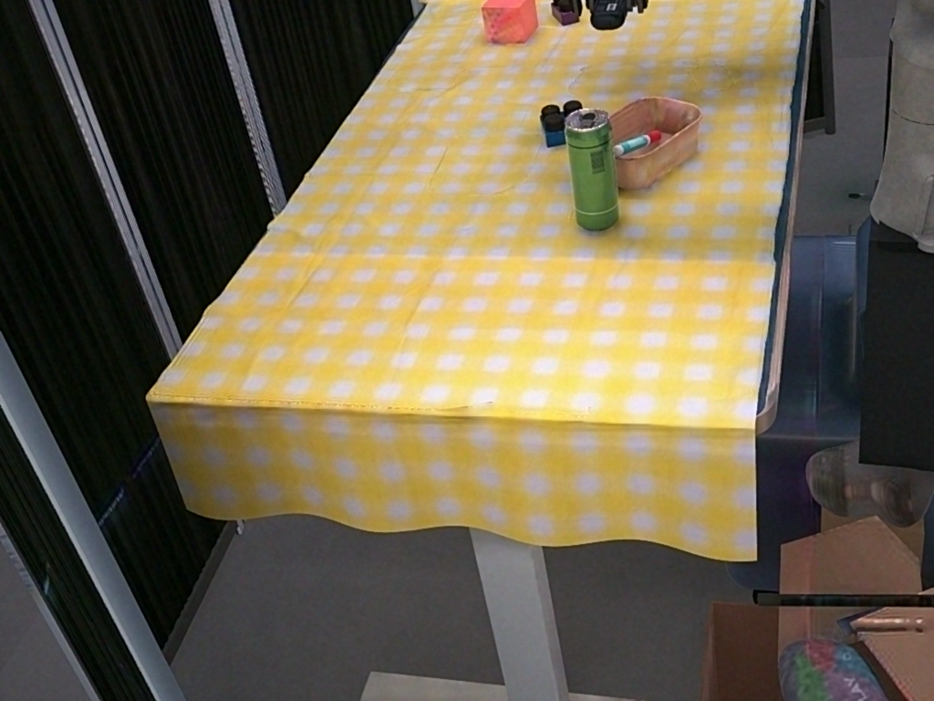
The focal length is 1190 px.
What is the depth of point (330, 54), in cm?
239.6
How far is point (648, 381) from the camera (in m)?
1.253
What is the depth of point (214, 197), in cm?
216.9
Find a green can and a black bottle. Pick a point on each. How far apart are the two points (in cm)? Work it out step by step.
Green can: at (582, 146), depth ≈ 142.7 cm
Black bottle: at (608, 18), depth ≈ 164.1 cm
Difference in the image plane ≈ 22.1 cm
Depth difference = 164.1 - 142.7 = 21.4 cm
Straight-line distance = √(difference in the image plane² + depth difference²) = √(22.1² + 21.4²) = 30.8 cm
